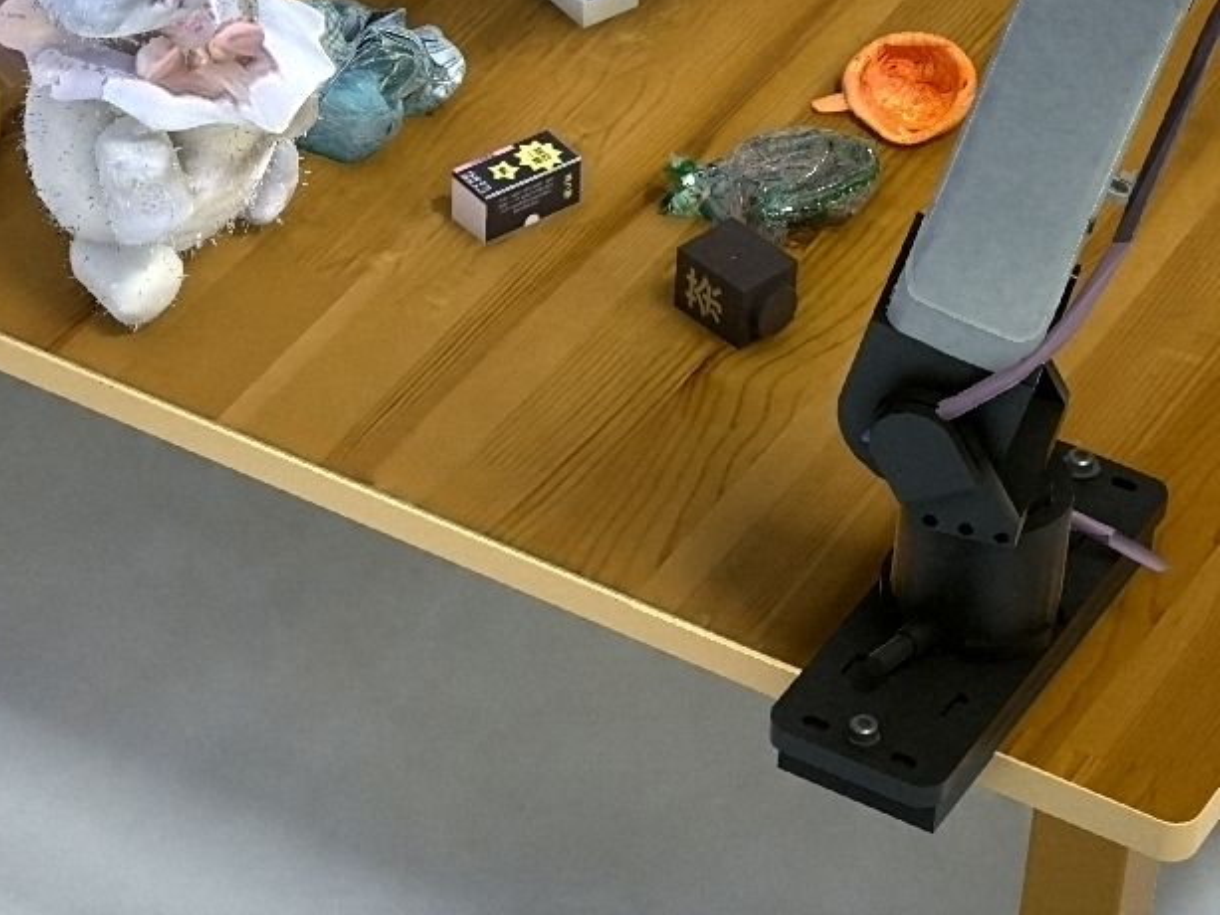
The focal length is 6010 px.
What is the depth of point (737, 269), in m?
2.341
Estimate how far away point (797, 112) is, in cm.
247.4
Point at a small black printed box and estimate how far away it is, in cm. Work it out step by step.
Location: (528, 195)
Opposite edges: (452, 213), (582, 157)
Size in the image = sqrt((582 - 452)^2 + (213 - 157)^2) = 142 px
Physical size: about 5.7 cm
Depth = focal length * physical size / size in the image = 6010 * 5.7 / 142 = 241.2 cm
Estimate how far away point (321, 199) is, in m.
2.414
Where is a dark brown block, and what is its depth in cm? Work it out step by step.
Location: (759, 281)
Opposite edges: (680, 246), (790, 320)
Size in the image = sqrt((790 - 680)^2 + (320 - 246)^2) = 133 px
Physical size: about 5.2 cm
Depth = focal length * physical size / size in the image = 6010 * 5.2 / 133 = 235.0 cm
